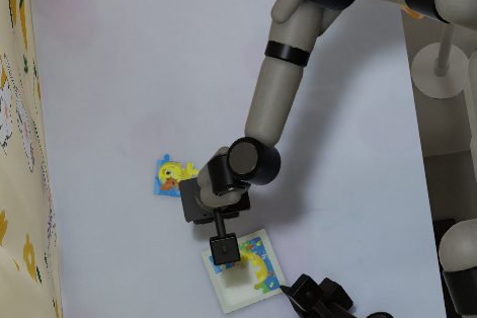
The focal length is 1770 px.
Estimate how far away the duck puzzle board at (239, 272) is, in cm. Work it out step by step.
Real span ~ 7.9 cm
Endpoints: (212, 283), (259, 265)
Span in the image = sqrt((259 - 212)**2 + (283 - 265)**2) = 50 px
Distance = focal length * real span / span in the image = 1770 * 7.9 / 50 = 279.7 cm
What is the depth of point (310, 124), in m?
2.847
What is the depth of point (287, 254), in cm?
280.9
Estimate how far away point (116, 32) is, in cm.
290.9
